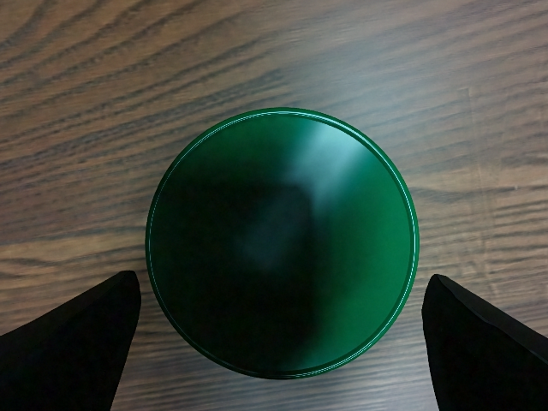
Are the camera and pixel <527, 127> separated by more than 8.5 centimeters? yes
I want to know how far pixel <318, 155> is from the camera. approximately 7.4 centimeters
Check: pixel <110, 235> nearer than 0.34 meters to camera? yes
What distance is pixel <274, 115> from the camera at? approximately 7.3 centimeters
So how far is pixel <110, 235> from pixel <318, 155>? approximately 12.8 centimeters
